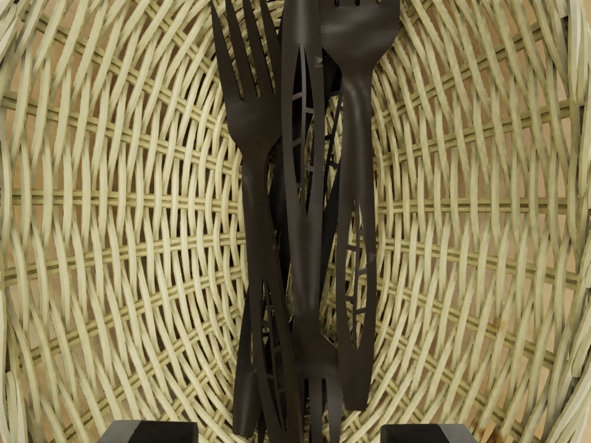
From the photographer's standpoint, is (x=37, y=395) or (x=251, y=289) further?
(x=251, y=289)

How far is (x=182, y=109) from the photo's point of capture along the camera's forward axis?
15.8 cm

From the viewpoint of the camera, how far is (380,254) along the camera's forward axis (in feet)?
0.540

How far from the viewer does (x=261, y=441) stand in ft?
0.529

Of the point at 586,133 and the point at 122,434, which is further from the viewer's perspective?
the point at 586,133

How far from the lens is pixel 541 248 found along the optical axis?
0.131 m

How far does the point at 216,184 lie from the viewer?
0.162 m

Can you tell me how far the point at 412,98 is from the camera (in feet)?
0.513

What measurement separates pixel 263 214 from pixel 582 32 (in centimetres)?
9.7

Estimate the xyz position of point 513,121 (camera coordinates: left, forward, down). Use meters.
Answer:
(-0.063, 0.133, -0.029)

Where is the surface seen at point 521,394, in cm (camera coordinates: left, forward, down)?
(-6.6, 13.3, 5.0)

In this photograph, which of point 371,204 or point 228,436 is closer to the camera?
point 371,204

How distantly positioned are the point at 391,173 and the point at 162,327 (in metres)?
0.099

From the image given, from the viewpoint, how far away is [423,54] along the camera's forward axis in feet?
0.492

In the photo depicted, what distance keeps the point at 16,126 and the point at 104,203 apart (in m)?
0.034

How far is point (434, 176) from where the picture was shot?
15.6 centimetres
